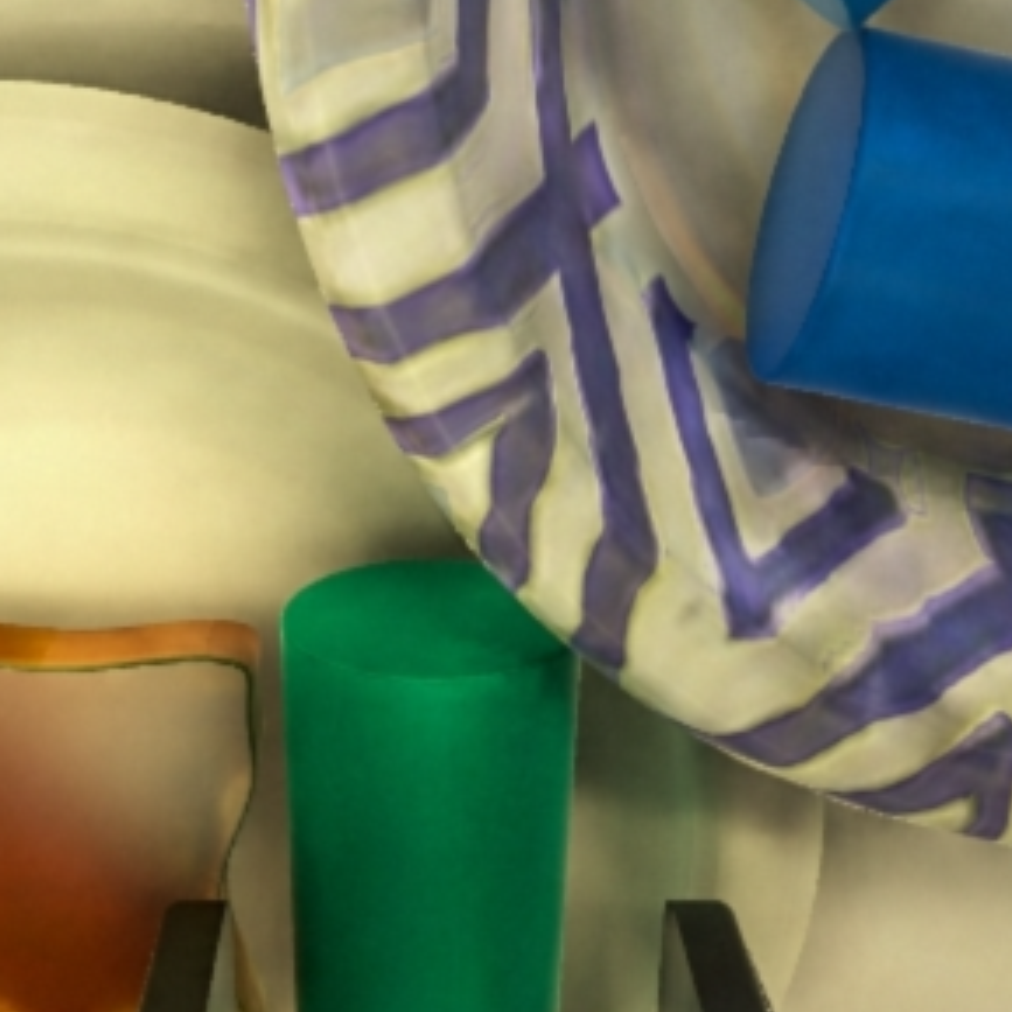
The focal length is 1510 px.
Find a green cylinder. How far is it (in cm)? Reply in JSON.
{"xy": [407, 653], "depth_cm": 13.3}
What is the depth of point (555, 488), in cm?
11.4
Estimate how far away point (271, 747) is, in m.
0.164
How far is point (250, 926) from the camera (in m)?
0.175
